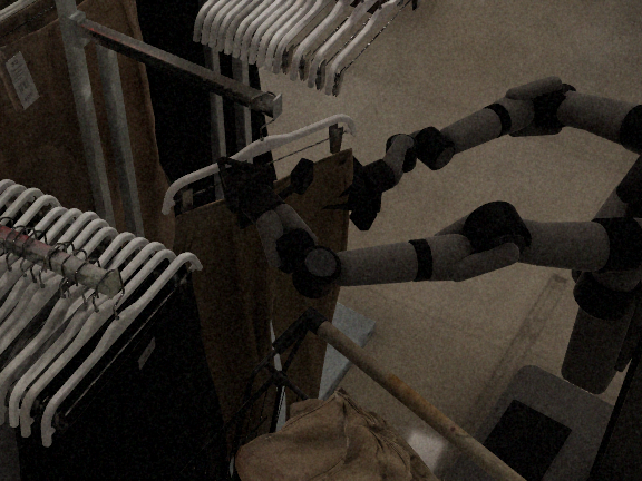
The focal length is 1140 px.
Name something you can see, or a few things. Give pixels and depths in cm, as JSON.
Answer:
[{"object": "hanging clothes", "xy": [40, 68], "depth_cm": 193.1}]

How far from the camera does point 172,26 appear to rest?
222.1 centimetres

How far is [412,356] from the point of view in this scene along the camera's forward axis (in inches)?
119.00

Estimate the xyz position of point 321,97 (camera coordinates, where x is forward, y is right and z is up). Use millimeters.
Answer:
(3721, 2, 467)

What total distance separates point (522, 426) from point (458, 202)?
3.118ft

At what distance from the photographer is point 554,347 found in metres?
3.05

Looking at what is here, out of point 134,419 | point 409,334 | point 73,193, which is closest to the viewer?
point 134,419

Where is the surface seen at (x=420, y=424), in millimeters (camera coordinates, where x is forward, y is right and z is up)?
(2880, 251, -464)

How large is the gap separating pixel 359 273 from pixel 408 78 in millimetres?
2205

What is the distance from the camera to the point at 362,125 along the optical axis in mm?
3633

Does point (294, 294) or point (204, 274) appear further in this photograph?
point (294, 294)

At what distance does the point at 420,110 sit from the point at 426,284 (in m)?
0.73

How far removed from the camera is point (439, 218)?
3363 millimetres

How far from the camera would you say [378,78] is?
3790 mm

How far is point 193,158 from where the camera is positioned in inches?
99.21

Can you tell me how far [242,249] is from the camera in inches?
76.68

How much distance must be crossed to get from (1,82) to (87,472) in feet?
2.27
